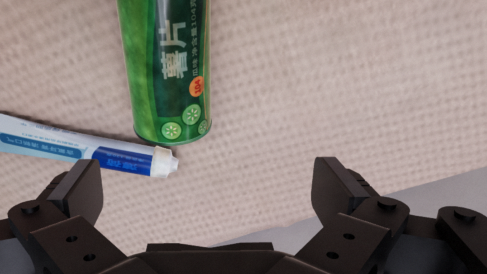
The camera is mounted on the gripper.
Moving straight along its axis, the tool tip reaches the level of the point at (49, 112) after 21 cm.
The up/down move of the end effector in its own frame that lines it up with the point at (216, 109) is 3 cm down.
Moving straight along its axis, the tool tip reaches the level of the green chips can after 12 cm.
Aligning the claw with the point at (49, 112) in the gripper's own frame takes 15 cm left and 3 cm down.
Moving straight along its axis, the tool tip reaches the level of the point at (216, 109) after 21 cm.
